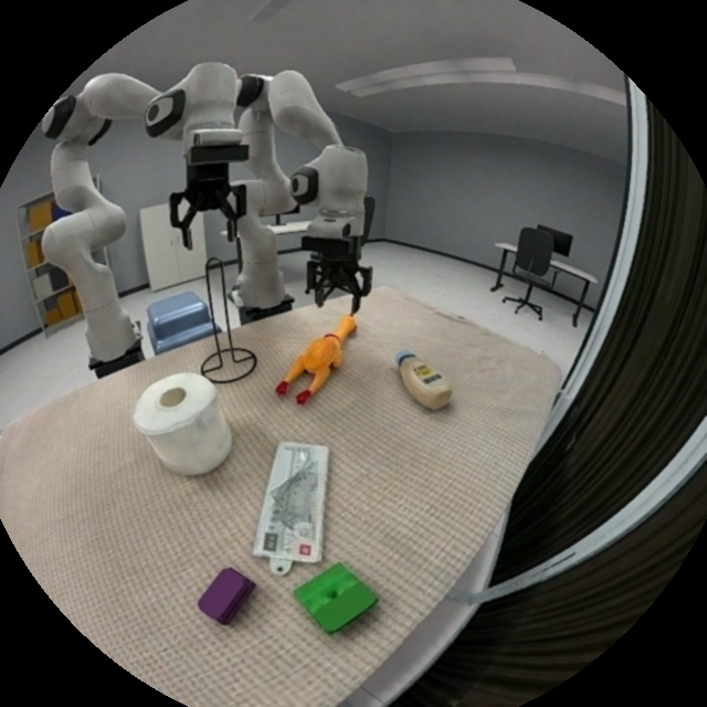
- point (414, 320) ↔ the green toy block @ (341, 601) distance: 71.7 centimeters
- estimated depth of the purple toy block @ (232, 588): 17.3 centimeters
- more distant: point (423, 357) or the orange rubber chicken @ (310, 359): point (423, 357)
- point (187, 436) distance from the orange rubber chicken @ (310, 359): 27.8 centimeters
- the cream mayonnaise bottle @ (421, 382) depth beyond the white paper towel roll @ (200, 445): 16.7 centimeters
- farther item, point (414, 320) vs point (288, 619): point (414, 320)
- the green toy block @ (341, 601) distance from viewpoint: 17.9 centimeters
